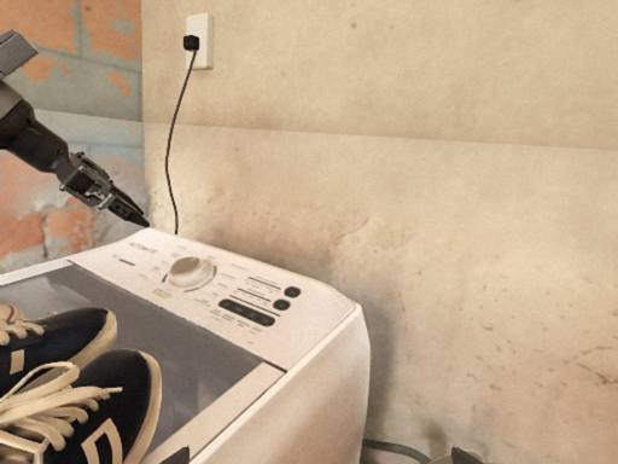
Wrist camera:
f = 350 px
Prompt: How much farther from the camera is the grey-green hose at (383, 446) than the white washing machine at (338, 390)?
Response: 11.4 centimeters

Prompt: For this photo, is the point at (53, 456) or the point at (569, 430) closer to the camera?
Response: the point at (53, 456)

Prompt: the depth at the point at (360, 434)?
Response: 56.1 centimeters

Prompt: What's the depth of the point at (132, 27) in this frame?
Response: 93.6 centimeters

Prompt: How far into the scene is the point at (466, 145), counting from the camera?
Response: 54.3 centimeters

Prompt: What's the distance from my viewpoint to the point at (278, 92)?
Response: 73.6 centimeters

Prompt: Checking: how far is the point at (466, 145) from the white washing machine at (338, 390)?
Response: 40.6 centimeters

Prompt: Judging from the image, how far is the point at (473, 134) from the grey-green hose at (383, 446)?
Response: 51.6 centimeters

